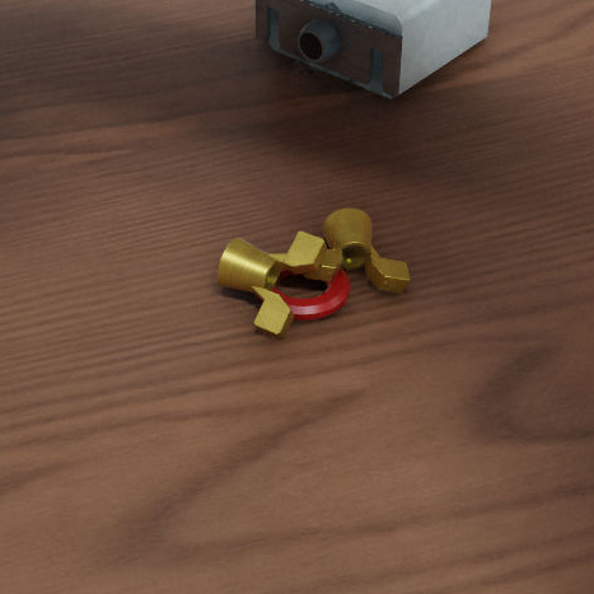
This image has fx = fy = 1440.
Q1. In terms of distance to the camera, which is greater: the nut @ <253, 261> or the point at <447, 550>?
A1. The nut @ <253, 261>.

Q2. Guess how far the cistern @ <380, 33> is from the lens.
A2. 66.8 centimeters.

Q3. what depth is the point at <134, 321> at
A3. 56.4 centimeters.

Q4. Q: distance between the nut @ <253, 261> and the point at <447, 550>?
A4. 13.9 centimeters.

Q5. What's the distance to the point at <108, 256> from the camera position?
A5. 59.6 centimeters.

